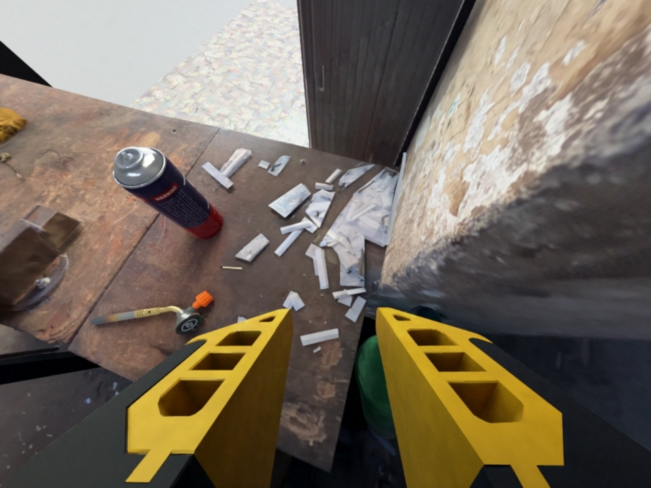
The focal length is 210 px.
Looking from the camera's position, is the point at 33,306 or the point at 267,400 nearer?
the point at 267,400

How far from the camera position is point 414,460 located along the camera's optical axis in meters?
0.056

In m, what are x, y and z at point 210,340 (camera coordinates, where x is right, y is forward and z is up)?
(-0.036, 0.066, -0.030)

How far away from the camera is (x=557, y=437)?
0.108ft

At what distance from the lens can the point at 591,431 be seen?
3.4 centimetres

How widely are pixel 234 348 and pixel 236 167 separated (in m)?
0.470

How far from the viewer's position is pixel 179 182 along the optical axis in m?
0.289

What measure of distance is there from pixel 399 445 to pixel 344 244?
32.1 cm

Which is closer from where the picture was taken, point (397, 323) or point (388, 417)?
point (397, 323)

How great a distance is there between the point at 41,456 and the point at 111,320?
433 millimetres

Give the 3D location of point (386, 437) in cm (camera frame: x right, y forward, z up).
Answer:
(12.1, 41.9, -38.7)

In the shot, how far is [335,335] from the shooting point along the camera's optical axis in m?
0.334

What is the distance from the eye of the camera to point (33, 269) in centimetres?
34.9

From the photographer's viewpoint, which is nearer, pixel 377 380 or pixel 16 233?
pixel 377 380

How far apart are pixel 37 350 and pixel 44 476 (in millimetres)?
718

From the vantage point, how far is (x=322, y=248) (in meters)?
0.388

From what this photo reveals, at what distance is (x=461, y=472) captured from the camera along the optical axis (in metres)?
0.035
